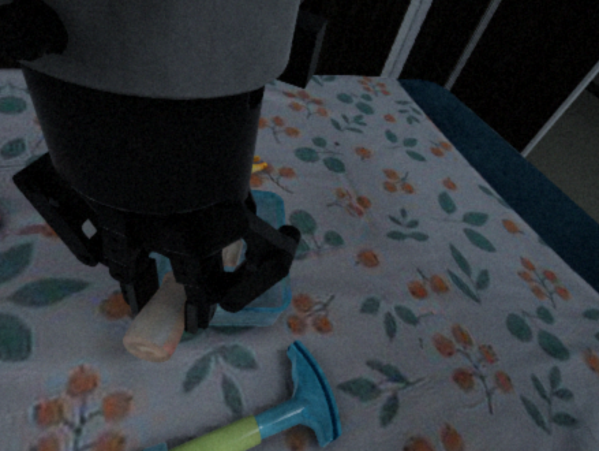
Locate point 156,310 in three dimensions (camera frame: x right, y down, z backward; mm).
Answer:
(-85, 51, -215)

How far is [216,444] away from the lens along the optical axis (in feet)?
0.745

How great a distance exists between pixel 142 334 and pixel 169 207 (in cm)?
11.2

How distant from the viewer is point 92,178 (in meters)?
0.116

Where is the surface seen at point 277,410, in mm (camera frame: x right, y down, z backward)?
(-15, 130, -250)

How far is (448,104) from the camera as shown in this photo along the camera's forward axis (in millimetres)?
722

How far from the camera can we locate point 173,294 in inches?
8.91

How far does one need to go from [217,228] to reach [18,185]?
0.304 ft

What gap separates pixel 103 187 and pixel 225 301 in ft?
0.311

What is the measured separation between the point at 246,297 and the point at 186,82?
120 millimetres

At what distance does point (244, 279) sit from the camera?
176 mm

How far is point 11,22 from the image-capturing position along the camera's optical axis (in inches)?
2.77

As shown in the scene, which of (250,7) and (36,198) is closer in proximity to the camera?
(250,7)

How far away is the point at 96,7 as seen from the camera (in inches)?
2.97

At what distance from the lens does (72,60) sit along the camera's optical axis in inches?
3.27

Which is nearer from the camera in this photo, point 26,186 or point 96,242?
point 26,186

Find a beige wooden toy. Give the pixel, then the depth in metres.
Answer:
(167, 316), 0.215 metres
